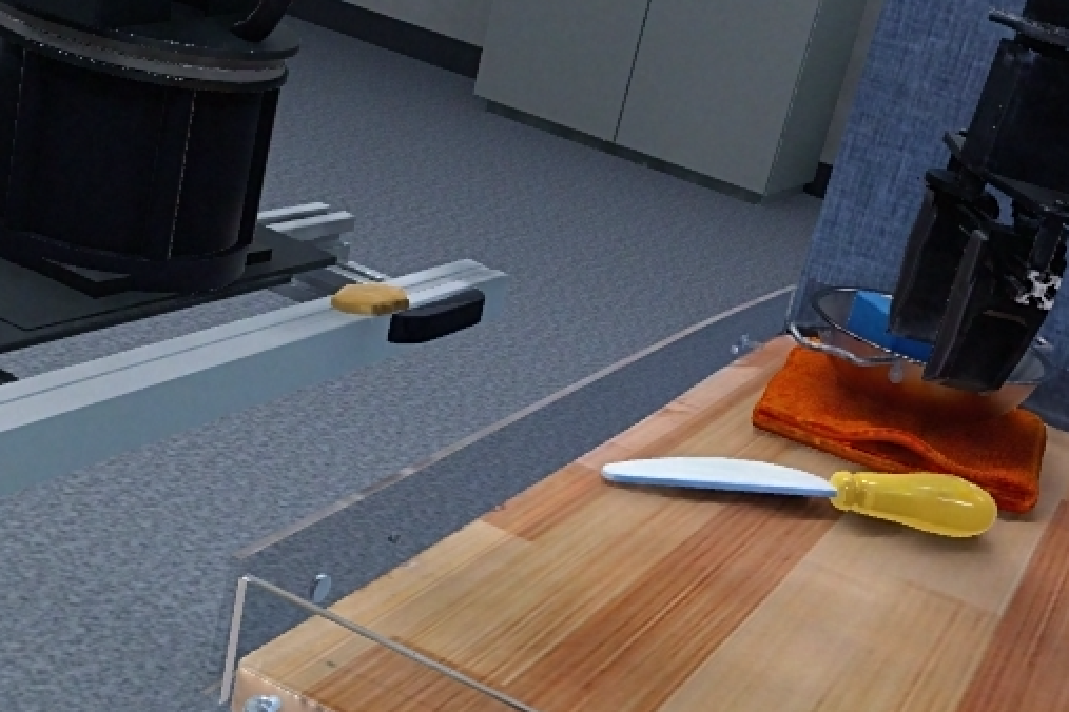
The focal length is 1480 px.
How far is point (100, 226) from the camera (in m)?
0.471
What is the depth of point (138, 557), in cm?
149.8
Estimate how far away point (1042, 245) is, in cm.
40.9
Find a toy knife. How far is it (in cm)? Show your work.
Position in the image: (930, 504)
Edges: (664, 458), (997, 512)
Size in pixels = sqrt((997 - 664)^2 + (512 - 458)^2) = 337 px
Actual size: about 10.9 cm
Depth = focal length * actual size / size in pixels = 1480 * 10.9 / 337 = 47.9 cm
